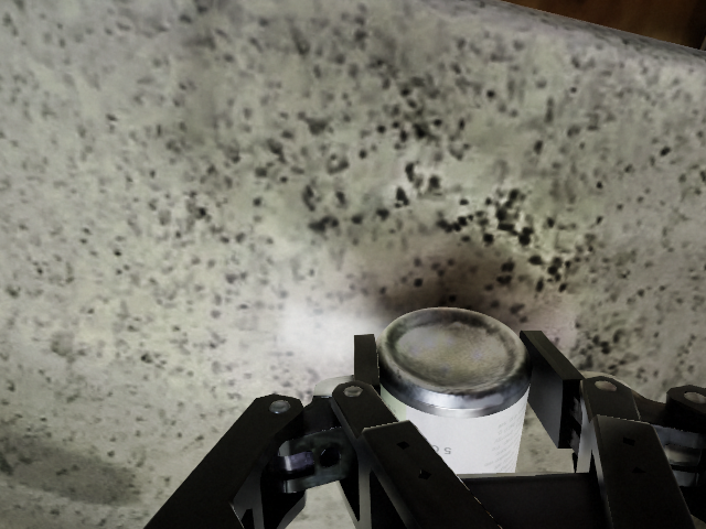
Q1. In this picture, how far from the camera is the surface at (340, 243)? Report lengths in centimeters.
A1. 18.5 centimeters

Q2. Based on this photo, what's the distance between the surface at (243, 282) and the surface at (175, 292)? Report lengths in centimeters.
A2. 2.9 centimeters

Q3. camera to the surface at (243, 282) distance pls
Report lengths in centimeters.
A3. 19.1 centimeters

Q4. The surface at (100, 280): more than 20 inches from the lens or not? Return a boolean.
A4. false

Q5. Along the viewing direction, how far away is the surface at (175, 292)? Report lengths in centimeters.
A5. 19.2 centimeters

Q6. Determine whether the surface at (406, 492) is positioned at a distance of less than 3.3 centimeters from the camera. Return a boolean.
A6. false

